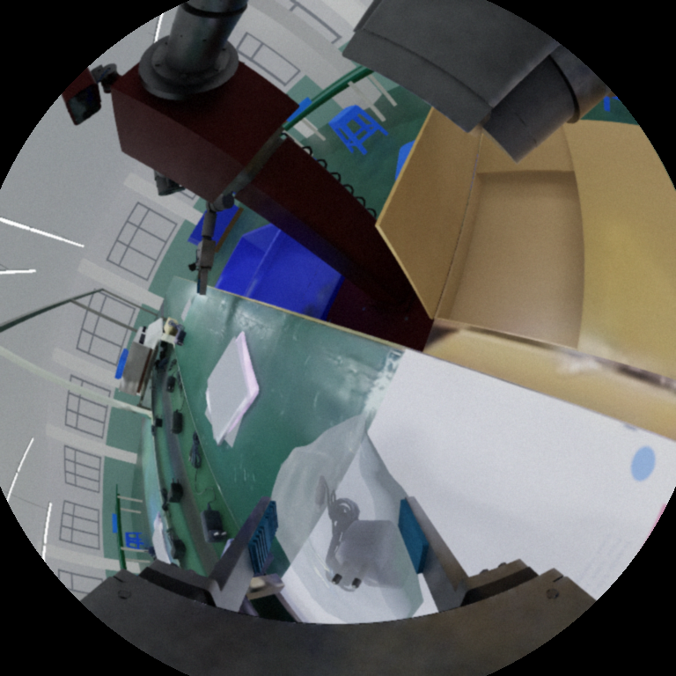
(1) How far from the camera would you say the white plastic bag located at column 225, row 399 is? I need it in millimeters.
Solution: Approximately 401 millimetres
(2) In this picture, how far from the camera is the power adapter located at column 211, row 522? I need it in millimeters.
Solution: Approximately 326 millimetres
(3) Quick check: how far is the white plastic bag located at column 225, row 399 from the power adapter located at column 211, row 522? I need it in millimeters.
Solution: Approximately 233 millimetres
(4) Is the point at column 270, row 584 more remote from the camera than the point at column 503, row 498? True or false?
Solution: True
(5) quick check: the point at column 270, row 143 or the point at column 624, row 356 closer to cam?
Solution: The point at column 624, row 356
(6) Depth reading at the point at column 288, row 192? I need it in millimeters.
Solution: Approximately 426 millimetres
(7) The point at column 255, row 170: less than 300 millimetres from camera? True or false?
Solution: False
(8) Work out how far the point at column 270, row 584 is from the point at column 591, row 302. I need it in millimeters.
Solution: Approximately 435 millimetres
